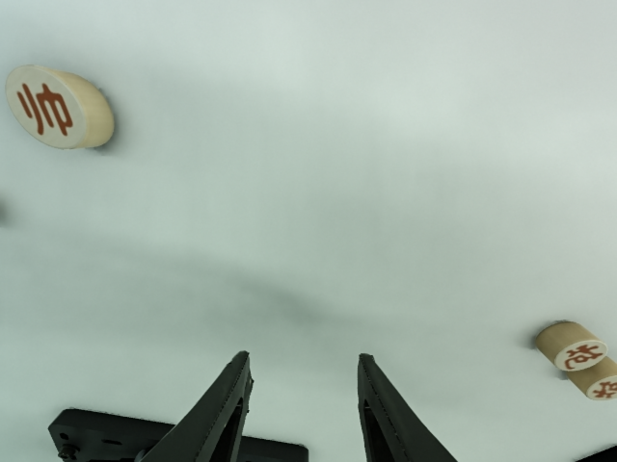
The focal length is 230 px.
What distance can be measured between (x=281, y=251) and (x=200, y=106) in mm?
68

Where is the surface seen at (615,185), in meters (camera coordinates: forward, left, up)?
(0.093, -0.126, 0.019)

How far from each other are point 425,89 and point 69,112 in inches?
4.74

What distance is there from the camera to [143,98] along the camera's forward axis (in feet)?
0.275

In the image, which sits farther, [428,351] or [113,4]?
[428,351]

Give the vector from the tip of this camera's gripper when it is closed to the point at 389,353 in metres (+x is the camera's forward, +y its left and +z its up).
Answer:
(0.050, -0.052, -0.023)

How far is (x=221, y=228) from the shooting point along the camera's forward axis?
0.348 feet

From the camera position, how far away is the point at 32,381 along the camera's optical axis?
162 mm

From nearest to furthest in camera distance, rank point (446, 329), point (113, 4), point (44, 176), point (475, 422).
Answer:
point (113, 4) → point (44, 176) → point (446, 329) → point (475, 422)

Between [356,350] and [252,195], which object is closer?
[252,195]

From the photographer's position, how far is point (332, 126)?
8.6 cm

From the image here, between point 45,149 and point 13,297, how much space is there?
9.9 cm

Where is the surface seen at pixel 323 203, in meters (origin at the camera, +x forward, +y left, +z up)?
(0.100, -0.007, 0.012)

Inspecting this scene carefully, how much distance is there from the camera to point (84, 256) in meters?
0.115

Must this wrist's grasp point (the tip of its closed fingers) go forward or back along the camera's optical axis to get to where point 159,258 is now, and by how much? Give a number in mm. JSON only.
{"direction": "forward", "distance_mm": 24}

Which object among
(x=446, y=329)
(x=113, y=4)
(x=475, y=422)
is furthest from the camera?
(x=475, y=422)

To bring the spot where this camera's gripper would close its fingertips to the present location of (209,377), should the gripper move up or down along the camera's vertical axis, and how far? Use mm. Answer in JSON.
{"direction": "down", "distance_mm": 48}

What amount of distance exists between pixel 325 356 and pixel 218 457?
0.084 metres

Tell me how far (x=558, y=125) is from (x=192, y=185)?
0.475 feet

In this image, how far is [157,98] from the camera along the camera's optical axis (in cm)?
8.4

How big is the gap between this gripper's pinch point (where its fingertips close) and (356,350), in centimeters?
6.2

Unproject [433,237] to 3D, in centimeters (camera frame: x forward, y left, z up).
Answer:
(10.5, -5.8, -0.3)

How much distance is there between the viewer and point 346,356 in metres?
0.142

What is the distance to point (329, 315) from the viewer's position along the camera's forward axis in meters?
0.128

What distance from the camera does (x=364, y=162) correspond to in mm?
92
